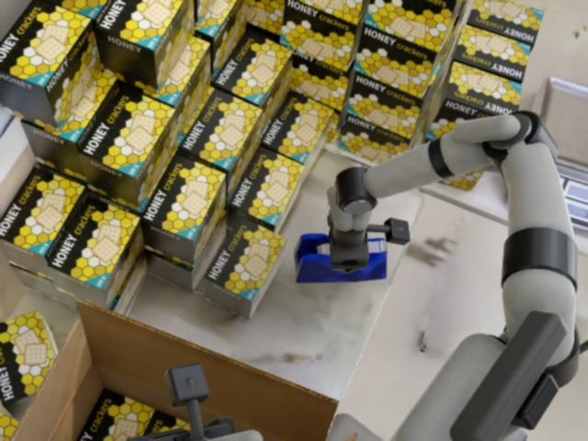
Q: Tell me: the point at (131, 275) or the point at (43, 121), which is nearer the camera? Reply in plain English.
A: Comparing the point at (131, 275) with the point at (43, 121), the nearer to the camera is the point at (43, 121).
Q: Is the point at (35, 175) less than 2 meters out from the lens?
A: yes
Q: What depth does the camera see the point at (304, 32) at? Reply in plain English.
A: Seen from the camera, the point at (304, 32) lies at a depth of 1.50 meters.
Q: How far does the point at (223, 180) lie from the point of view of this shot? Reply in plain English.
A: In camera coordinates, the point at (223, 180) has a depth of 1.44 meters.
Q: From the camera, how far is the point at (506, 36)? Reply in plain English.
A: Seen from the camera, the point at (506, 36) lies at a depth of 1.62 meters.
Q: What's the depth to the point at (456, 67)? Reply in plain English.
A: The range from the camera to the point at (456, 67) is 1.56 meters.
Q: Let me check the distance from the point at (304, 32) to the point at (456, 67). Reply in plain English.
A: From the point at (304, 32) to the point at (456, 67) it is 0.31 meters.
